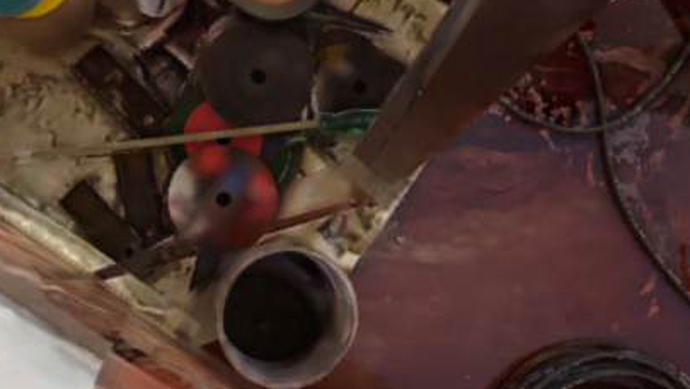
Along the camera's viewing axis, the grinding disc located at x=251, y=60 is 30.4 inches out.
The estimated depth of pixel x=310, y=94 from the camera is 30.9 inches.
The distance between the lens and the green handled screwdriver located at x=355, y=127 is 30.4 inches.
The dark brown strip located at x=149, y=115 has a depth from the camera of 29.7 inches.
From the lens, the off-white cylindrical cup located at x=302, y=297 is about 30.9 inches away.
